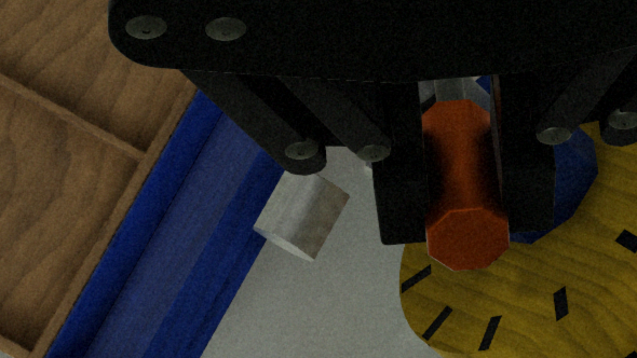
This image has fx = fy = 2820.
[request] Let me know how far beyond pixel 473,176 pixel 156,204 sits along the viewing direction.
[reply] 211 mm.
[request] how much deeper in the frame is pixel 162,101 than pixel 420,121
[reply] 242 mm.
[request] How far off is pixel 181,85 from pixel 84,301?
[reply] 55 mm.
[request] For the log: distance between pixel 156,204 and pixel 162,101?
[reply] 27 mm.
[request] Please compute the straight-line distance between pixel 556,154 and pixel 420,121.
[reply] 87 mm.
[request] I'd like the distance from the camera to pixel 556,154.
[reply] 478 mm.
[request] Range to pixel 84,301?
[reply] 619 mm.
[request] What's the distance from my viewpoint to pixel 181,85?
[reply] 638 mm.
